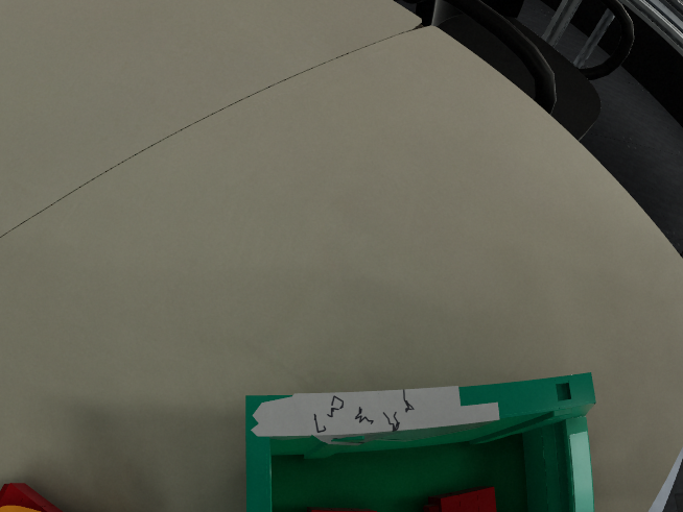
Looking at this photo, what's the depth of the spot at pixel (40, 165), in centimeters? 23.6 cm
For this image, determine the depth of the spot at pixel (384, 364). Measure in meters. 0.223 m
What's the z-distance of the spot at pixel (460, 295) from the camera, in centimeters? 25.1 cm
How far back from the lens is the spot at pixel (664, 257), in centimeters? 31.0 cm
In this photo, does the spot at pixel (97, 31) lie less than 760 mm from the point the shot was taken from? Yes
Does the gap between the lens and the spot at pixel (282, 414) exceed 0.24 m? No
